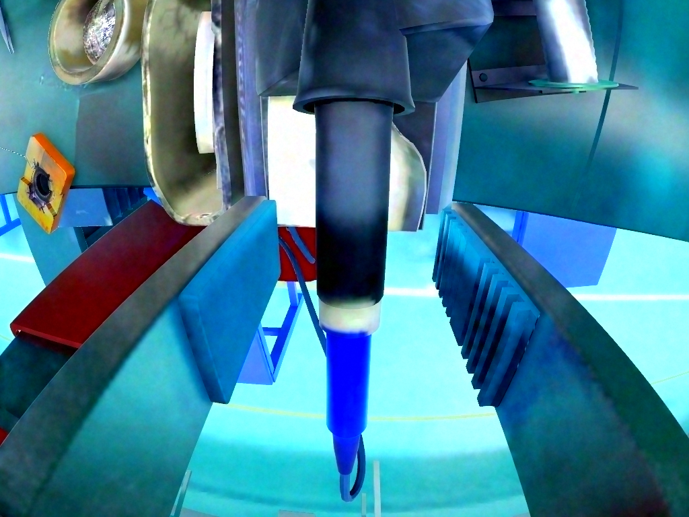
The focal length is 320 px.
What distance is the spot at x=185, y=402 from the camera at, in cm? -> About 3.8cm.
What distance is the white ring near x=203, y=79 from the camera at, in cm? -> About 12.0cm.
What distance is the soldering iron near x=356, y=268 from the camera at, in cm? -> About 7.8cm.
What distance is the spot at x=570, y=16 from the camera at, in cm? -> About 11.3cm.
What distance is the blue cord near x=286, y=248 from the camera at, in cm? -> About 25.7cm.
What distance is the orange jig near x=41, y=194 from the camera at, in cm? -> About 24.2cm.
